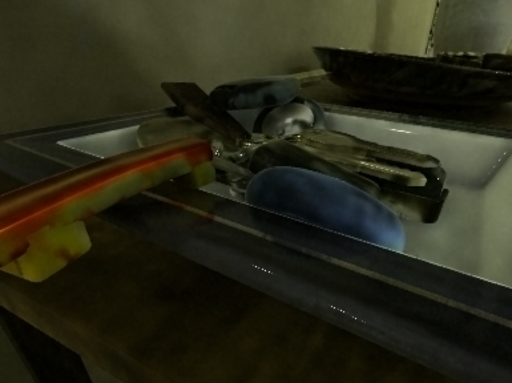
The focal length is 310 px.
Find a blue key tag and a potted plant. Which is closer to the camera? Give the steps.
Blue key tag: at (307, 189), depth ~ 5.5 cm
Potted plant: at (496, 21), depth ~ 61.5 cm
Comparison: 5.5 < 61.5
Answer: blue key tag
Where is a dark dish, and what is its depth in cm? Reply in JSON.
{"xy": [358, 75], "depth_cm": 30.7}
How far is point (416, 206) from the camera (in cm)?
10.1
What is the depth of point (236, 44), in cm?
30.4
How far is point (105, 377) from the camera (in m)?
0.264
